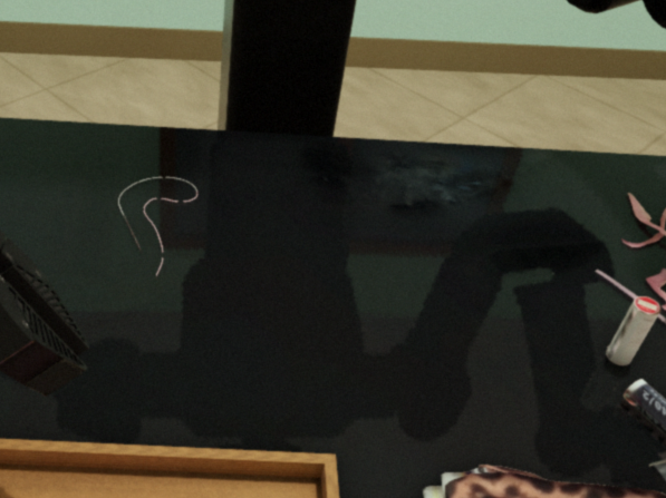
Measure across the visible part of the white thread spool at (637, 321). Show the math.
True span ≈ 6.2 cm
Edge pixels: (613, 363), (651, 298)
Span in pixels = √((651 − 613)² + (363 − 298)²) = 75 px
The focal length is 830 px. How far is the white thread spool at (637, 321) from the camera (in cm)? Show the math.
Depth = focal length × true span / span in pixels = 830 × 6.2 / 75 = 68.6 cm
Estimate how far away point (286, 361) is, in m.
0.652
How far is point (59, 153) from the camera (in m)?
0.832
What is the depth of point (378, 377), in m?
0.648
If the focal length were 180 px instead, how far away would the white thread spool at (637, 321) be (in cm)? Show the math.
Depth = focal length × true span / span in pixels = 180 × 6.2 / 75 = 14.9 cm
